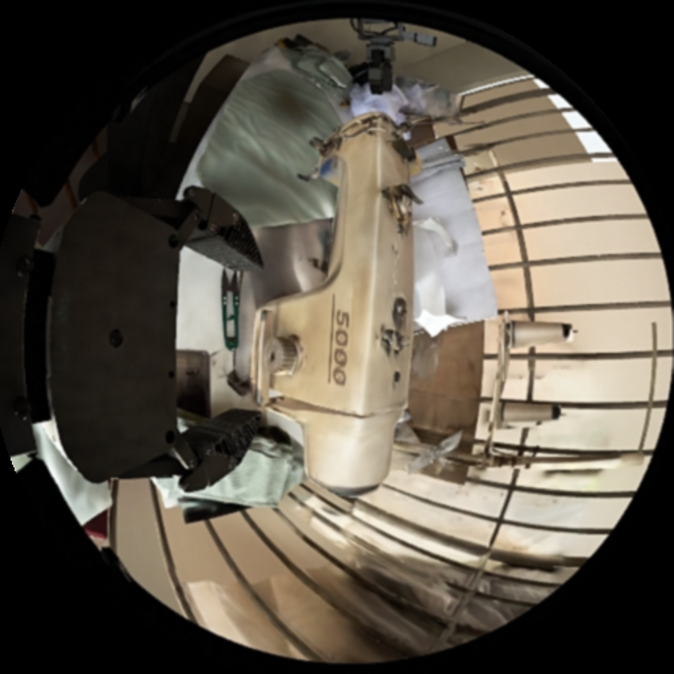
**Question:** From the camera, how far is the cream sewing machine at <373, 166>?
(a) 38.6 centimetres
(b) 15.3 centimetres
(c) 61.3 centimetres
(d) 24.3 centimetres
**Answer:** (d) 24.3 centimetres

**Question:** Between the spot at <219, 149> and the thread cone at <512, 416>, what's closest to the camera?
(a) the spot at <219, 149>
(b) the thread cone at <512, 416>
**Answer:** (a) the spot at <219, 149>

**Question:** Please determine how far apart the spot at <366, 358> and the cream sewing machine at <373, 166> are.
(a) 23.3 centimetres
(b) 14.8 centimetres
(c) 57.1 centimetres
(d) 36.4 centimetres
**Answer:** (a) 23.3 centimetres

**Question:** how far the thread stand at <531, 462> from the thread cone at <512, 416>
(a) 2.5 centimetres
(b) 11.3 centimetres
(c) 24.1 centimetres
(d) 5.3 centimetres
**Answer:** (b) 11.3 centimetres

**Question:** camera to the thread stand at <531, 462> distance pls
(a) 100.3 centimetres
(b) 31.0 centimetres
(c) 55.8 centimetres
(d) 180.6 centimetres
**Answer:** (b) 31.0 centimetres

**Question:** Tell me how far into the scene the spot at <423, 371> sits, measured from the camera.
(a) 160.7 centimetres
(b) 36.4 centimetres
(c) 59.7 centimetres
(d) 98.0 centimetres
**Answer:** (c) 59.7 centimetres

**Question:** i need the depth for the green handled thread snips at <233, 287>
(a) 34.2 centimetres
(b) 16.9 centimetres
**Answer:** (a) 34.2 centimetres

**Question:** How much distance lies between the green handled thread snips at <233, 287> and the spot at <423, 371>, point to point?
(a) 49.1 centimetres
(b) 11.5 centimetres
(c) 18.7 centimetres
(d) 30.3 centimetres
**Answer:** (a) 49.1 centimetres

